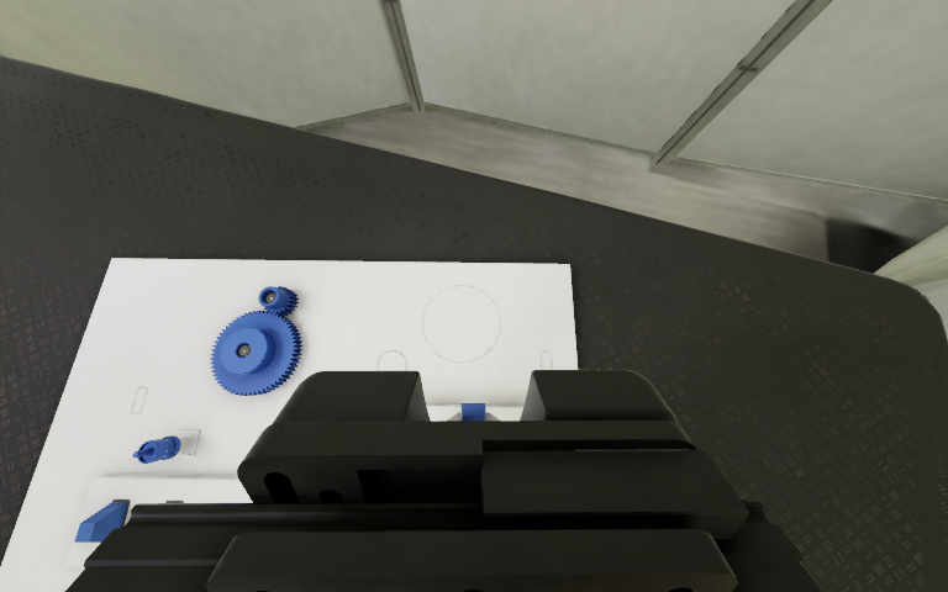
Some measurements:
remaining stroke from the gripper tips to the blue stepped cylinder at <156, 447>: 0.8 in
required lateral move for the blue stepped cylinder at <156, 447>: left
